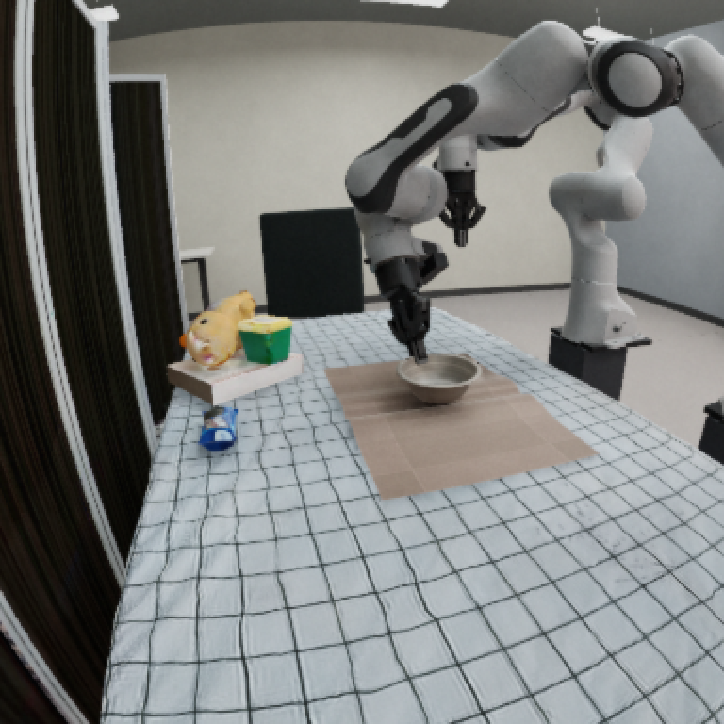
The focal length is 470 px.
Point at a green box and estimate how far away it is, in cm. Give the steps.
Pixel: (276, 345)
Edge pixels: (243, 348), (290, 345)
Apparent size = √((290 − 243)² + (348 − 345)²) = 47 px
Actual size ≈ 8.6 cm
Distance = focal length × actual size ÷ apparent size = 470 × 8.6 ÷ 47 = 86.0 cm
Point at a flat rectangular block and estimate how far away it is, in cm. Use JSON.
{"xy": [212, 387], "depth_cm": 76.3}
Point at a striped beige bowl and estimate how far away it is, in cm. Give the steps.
Pixel: (421, 378)
Edge pixels: (401, 378), (478, 378)
Apparent size = 478 − 401 = 77 px
Actual size ≈ 11.5 cm
Distance = focal length × actual size ÷ apparent size = 470 × 11.5 ÷ 77 = 70.2 cm
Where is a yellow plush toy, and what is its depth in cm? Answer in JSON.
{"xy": [213, 345], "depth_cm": 80.1}
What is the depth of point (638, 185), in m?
0.750
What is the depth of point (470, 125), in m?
0.549
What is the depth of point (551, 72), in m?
0.464
